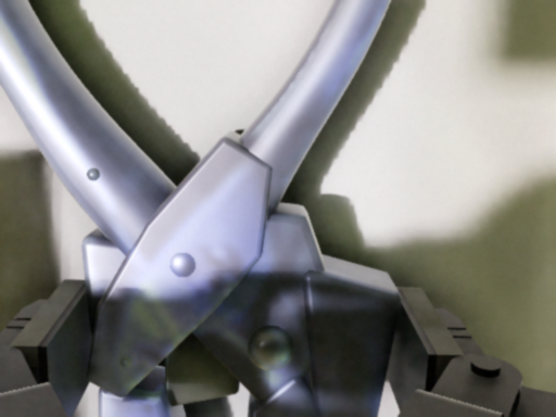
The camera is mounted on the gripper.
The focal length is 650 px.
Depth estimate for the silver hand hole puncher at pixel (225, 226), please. 13.4 cm
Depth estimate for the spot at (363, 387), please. 14.1 cm
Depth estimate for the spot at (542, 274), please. 16.0 cm
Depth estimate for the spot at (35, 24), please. 13.6 cm
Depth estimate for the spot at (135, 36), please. 14.7 cm
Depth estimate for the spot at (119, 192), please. 13.3 cm
